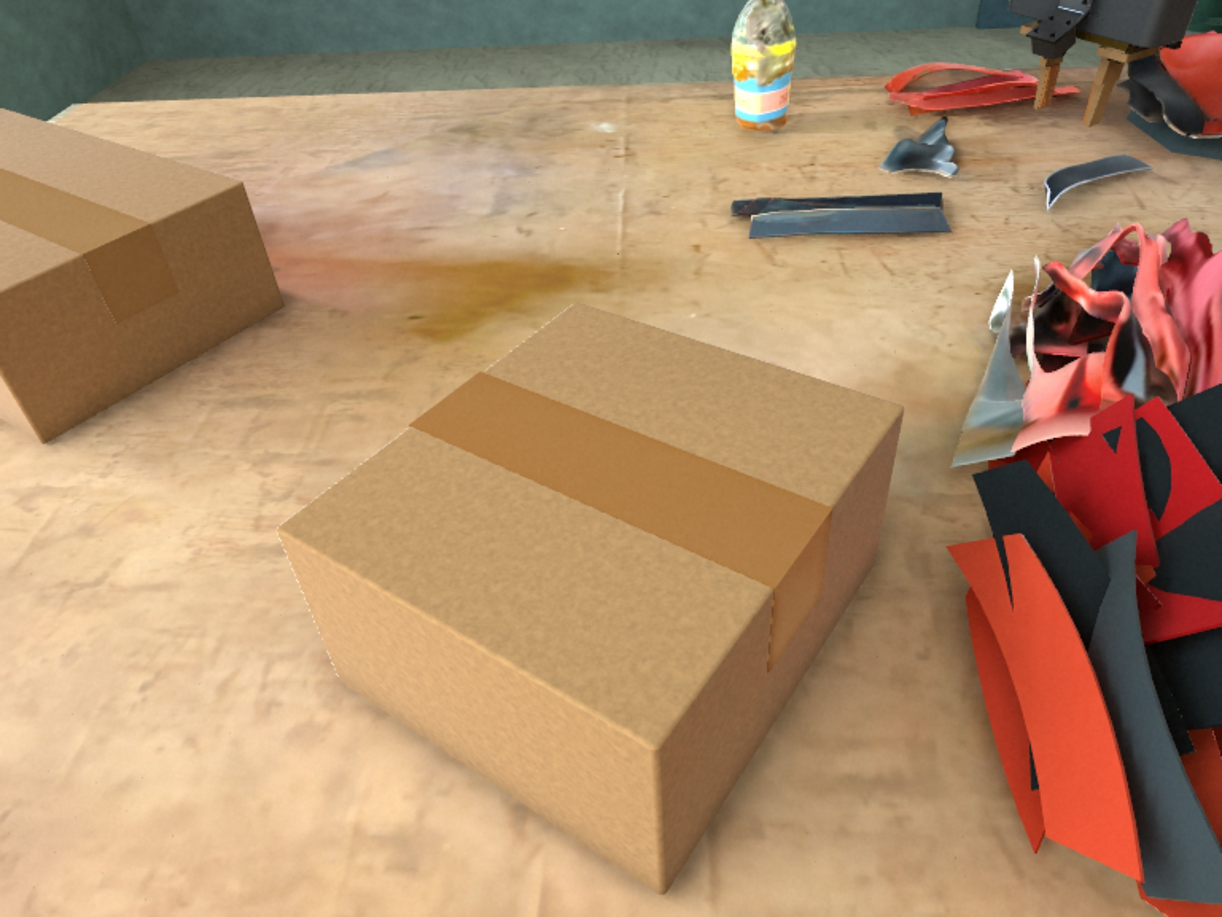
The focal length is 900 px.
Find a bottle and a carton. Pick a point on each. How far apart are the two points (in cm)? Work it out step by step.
Bottle: at (775, 99), depth ≈ 87.6 cm
Carton: at (653, 612), depth ≈ 31.0 cm
Offset in the image plane ≈ 42.9 cm
Depth offset = 87.6 - 31.0 = 56.6 cm
Distance = √(offset in the image plane² + depth offset²) = √(42.9² + 56.6²) = 71.0 cm
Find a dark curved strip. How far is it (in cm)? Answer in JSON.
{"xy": [1095, 171], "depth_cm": 76.7}
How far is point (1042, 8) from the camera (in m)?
0.727
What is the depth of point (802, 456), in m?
0.368
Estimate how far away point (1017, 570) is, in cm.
38.3
